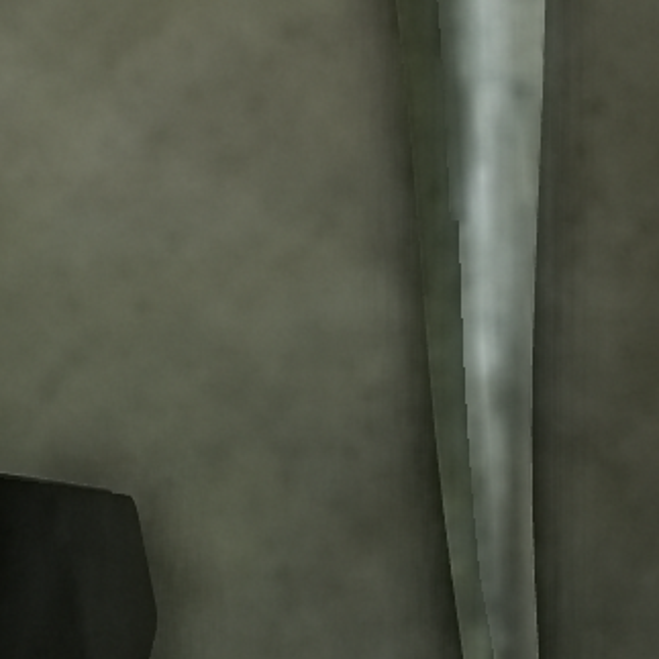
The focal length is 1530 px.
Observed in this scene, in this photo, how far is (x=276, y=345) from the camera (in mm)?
130

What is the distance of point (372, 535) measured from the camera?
124 mm

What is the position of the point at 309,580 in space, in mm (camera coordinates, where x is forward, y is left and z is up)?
(124, 2, -20)

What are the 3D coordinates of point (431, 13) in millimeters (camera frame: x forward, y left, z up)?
(134, -9, 27)

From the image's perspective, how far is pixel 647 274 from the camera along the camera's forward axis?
0.127m

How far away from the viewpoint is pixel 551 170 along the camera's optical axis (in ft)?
0.431

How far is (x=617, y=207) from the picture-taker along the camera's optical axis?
13.0 centimetres

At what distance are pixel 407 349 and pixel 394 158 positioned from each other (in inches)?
0.68

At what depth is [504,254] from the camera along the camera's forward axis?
126 millimetres

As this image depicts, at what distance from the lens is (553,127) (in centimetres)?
13.3

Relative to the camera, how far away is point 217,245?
0.134m

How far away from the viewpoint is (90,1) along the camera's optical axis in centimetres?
14.2

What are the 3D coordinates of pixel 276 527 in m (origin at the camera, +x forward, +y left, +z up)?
(0.126, 0.004, -0.016)
